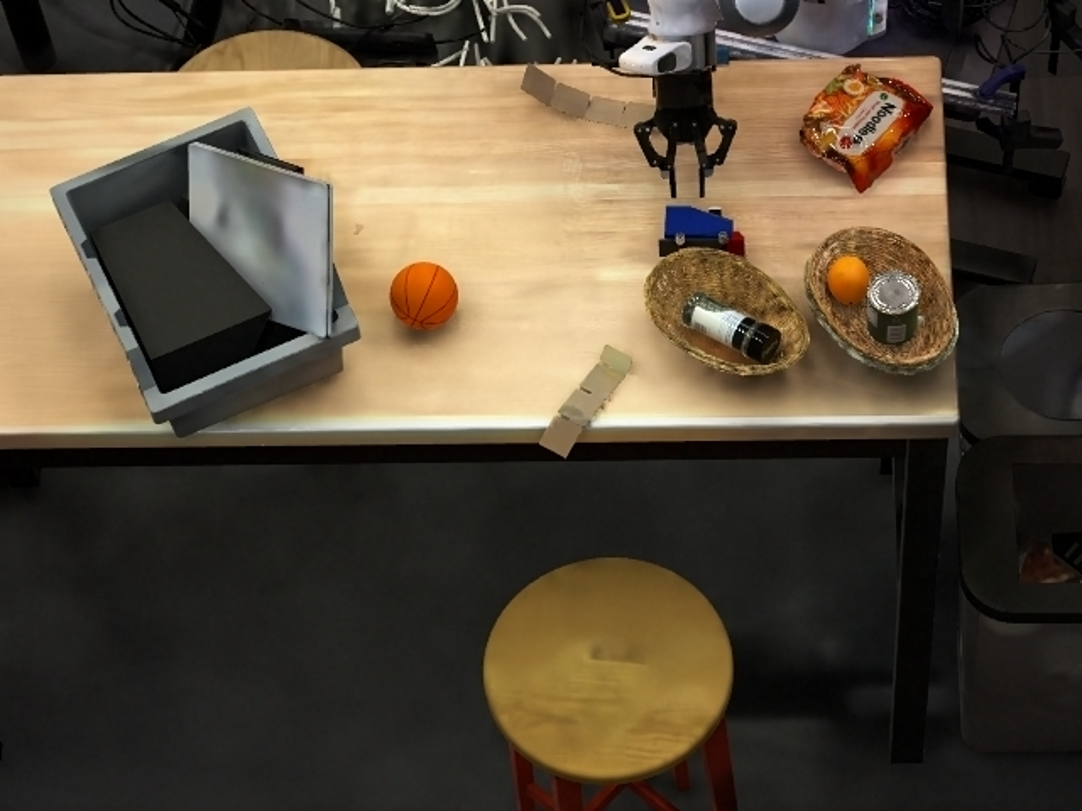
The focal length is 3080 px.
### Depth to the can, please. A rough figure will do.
3.9 m

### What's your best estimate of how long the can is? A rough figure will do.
0.1 m

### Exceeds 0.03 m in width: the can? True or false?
True

